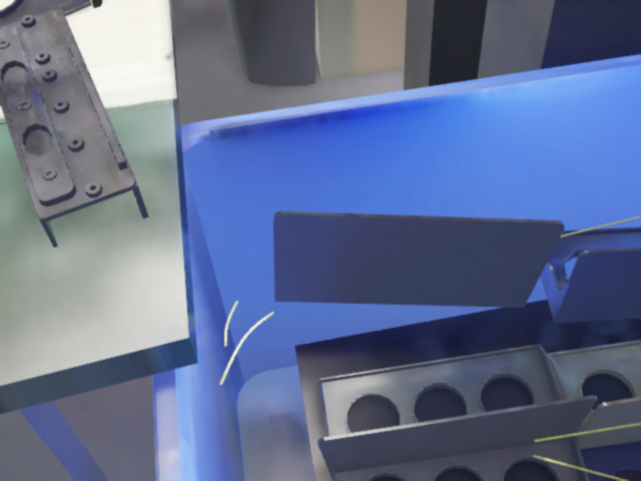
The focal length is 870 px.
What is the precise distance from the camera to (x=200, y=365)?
53.4 cm

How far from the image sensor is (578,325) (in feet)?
2.291

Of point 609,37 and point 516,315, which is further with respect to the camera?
point 516,315

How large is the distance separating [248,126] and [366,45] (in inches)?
37.45

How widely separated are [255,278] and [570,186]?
24.6 centimetres

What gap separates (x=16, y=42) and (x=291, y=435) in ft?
1.310

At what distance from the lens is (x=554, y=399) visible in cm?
65.3

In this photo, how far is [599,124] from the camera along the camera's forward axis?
60.2 cm

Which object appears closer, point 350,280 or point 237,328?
point 350,280

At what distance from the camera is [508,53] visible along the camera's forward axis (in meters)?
0.754

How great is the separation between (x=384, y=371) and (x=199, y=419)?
223 millimetres

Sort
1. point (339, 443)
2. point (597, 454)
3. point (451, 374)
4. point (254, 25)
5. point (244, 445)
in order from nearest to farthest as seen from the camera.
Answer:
point (339, 443) → point (597, 454) → point (451, 374) → point (244, 445) → point (254, 25)

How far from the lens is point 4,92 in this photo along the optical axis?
0.449 metres

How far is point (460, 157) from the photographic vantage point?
605 mm

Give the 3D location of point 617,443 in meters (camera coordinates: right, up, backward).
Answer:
(0.215, -0.147, -0.630)

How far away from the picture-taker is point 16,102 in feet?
1.457

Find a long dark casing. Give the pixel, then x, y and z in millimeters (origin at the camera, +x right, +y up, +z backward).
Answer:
(68,141), at (-124, 48, -428)

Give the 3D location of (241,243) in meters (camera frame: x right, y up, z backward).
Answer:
(-0.058, -0.002, -0.637)
